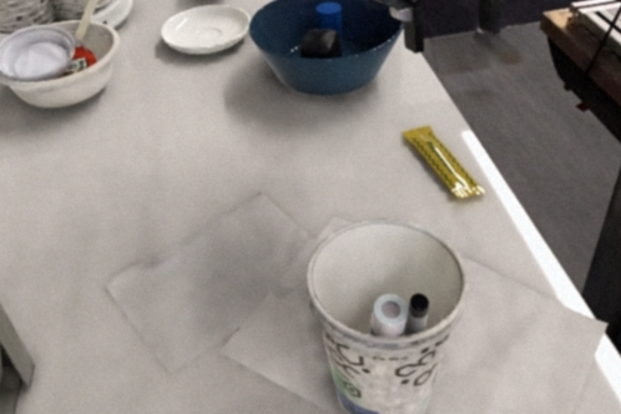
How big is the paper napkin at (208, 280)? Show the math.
Physical span ≈ 16.3 cm
Endpoints: (137, 328), (295, 223)
Span in the image = √((295 - 137)² + (328 - 223)²) = 190 px
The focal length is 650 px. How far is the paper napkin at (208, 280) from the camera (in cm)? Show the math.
Distance from the camera = focal length × physical span / span in the image = 650 × 16.3 / 190 = 55.8 cm
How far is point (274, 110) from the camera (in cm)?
72.7
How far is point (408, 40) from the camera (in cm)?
52.5
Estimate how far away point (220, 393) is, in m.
0.460
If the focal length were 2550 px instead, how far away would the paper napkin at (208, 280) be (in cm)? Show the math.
Distance from the camera = focal length × physical span / span in the image = 2550 × 16.3 / 190 = 218.8 cm
